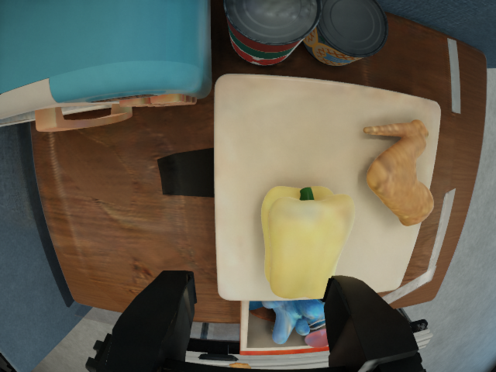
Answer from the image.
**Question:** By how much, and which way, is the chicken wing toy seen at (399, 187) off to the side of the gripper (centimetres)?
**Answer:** Roughly 7.9 cm to the right.

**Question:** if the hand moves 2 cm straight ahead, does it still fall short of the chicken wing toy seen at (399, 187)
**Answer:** Yes.

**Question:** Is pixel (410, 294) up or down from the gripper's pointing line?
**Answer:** It's down.

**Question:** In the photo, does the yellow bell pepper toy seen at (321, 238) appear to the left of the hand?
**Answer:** No.

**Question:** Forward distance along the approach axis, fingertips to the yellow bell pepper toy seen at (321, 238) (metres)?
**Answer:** Estimated 0.022 m.

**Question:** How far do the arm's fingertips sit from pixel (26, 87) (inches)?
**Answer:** Looks like 5.3 in.

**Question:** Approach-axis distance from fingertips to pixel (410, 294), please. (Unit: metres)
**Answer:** Close to 0.140 m.

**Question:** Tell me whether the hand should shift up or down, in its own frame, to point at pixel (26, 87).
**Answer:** Go up.

